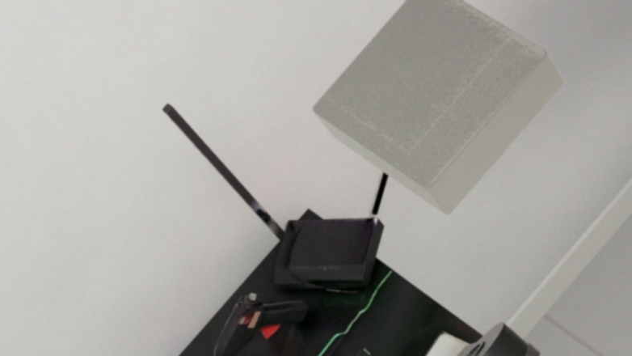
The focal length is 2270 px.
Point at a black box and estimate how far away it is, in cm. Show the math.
Location: (305, 254)
Edges: (278, 254), (377, 252)
Size in the image = sqrt((377 - 278)^2 + (254 - 252)^2) = 99 px
Physical size: about 17.5 cm
Distance from the camera = focal length * physical size / size in the image = 2270 * 17.5 / 99 = 401.3 cm
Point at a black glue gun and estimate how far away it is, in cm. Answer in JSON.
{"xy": [240, 324], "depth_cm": 374.4}
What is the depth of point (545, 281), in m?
4.534
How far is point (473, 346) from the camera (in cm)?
291.1
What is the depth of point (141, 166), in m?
3.638
